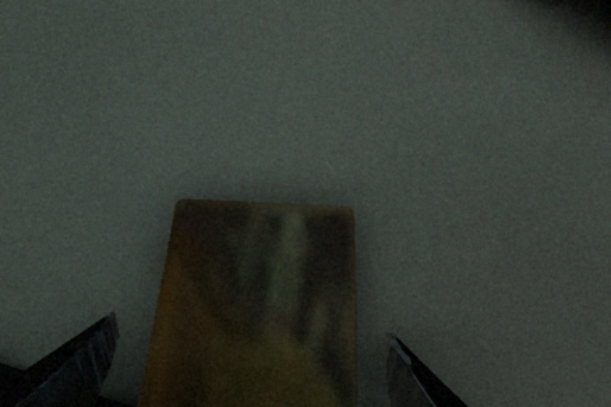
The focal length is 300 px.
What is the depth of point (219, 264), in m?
0.096
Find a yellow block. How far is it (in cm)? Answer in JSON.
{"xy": [255, 287], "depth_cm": 9.3}
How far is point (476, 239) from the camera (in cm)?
12.5
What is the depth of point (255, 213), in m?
0.103
